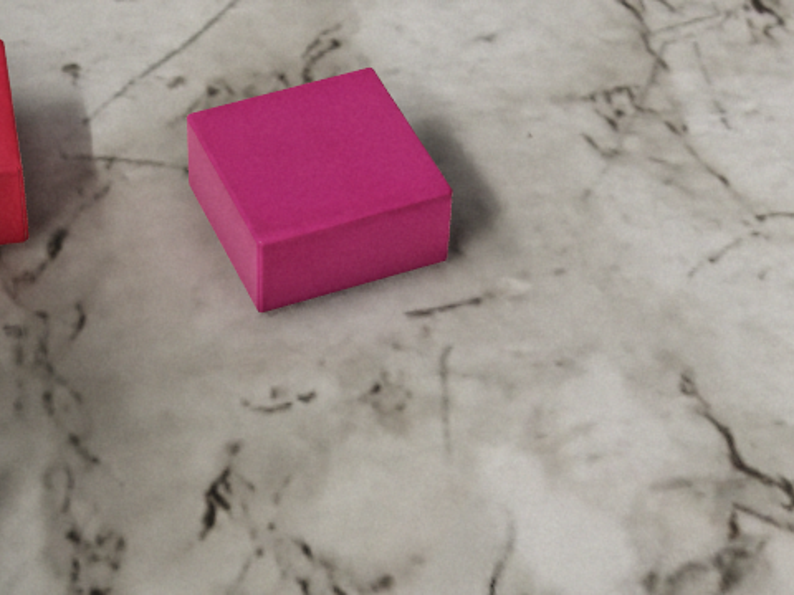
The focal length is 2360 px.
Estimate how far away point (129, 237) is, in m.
0.352
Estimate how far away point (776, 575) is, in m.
0.308
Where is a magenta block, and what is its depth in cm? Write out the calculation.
Position in the image: (272, 187)
Edges: (208, 218), (429, 155)
Size in pixels = √((429 - 208)² + (218 - 155)²) = 230 px
Real size ≈ 3.4 cm
Distance from the camera = focal length · real size / size in pixels = 2360 · 3.4 / 230 = 34.9 cm
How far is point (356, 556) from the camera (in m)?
0.310
